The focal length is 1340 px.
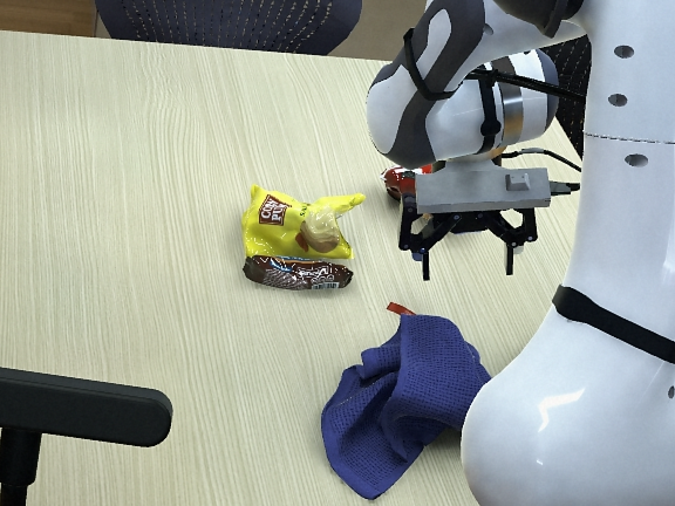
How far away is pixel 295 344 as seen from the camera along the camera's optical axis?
4.888ft

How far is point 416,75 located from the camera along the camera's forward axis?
1150 mm

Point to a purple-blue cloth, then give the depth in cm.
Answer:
[399, 375], 134.0 cm

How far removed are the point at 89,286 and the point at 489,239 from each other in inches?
20.94

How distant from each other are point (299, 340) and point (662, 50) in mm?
788

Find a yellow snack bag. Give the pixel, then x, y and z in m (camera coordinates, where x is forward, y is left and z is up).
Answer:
[273, 225], at (1.577, 0.075, 0.032)

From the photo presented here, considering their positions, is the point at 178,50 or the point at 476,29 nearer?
the point at 476,29

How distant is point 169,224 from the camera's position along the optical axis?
1620mm

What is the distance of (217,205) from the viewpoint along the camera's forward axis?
65.78 inches

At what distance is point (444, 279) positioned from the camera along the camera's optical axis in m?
1.64

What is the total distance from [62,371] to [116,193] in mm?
330

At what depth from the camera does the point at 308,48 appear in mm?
2380

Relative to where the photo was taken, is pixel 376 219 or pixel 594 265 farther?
pixel 376 219

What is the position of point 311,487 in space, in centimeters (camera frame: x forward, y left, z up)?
(132.3, 2.6, -23.2)

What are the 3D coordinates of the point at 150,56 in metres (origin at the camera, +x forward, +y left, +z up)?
(1.930, 0.269, 0.283)

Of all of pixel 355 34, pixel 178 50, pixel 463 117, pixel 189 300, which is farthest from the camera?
pixel 355 34

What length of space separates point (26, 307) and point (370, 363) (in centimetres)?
37.8

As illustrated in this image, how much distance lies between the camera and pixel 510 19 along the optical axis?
1053 millimetres

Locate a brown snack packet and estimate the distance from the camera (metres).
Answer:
(281, 266), 1.566 metres

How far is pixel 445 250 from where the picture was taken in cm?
169.5
